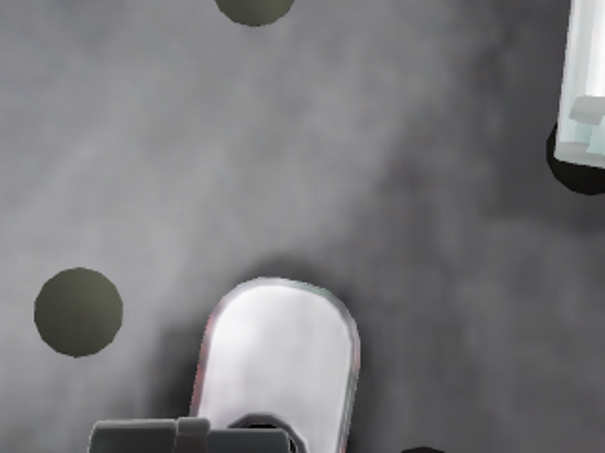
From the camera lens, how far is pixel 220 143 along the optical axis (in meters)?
0.108

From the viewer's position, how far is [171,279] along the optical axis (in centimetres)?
10.7

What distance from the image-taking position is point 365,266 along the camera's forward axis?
0.107 m

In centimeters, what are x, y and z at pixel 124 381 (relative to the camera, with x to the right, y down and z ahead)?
(-1.2, 1.0, 10.6)

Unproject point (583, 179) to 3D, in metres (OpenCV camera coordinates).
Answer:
(0.019, -0.003, 0.109)

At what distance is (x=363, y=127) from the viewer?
109 millimetres

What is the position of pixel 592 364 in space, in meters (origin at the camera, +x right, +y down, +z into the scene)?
(0.019, 0.009, 0.108)

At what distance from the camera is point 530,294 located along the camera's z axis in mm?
108

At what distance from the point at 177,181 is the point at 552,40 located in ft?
0.090

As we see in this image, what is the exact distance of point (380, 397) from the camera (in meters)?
0.106

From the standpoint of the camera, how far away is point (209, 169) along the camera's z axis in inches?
4.24

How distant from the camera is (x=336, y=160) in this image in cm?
10.8

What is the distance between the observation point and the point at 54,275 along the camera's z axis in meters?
0.106
